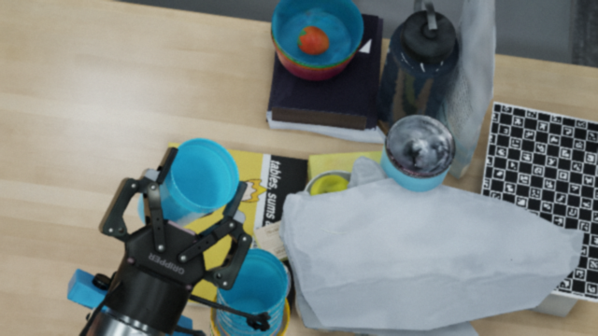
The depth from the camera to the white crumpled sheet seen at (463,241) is 161 cm.
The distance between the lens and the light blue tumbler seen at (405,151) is 160 cm.
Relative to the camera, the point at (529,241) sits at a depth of 163 cm.
